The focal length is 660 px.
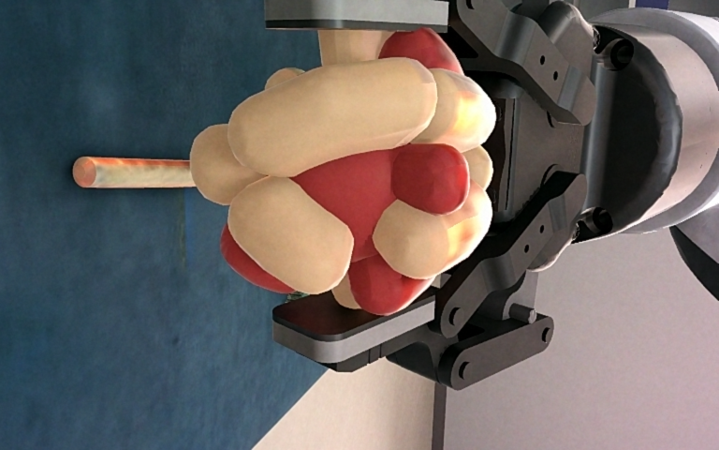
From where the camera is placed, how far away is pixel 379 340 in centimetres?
15.3

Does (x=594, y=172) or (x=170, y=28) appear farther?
(x=170, y=28)

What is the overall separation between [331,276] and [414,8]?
0.059m

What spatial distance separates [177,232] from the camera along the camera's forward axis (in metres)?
0.395

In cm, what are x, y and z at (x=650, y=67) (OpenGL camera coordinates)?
(8.9, 4.8, -20.1)

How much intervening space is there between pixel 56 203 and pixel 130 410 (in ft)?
0.438

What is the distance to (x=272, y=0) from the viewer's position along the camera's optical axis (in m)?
0.132

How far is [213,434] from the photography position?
460 mm

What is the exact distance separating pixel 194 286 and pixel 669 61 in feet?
1.003

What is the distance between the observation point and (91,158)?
0.310 m

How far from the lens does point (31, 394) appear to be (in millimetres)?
307

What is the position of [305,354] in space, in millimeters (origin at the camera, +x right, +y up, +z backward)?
(-12, -29, -146)

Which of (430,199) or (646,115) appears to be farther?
(646,115)

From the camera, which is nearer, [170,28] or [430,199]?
[430,199]

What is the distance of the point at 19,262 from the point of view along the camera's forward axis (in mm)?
292

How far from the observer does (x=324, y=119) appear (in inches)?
4.69

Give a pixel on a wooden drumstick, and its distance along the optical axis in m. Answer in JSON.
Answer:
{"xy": [146, 171], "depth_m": 0.341}

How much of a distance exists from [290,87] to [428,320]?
7.3cm
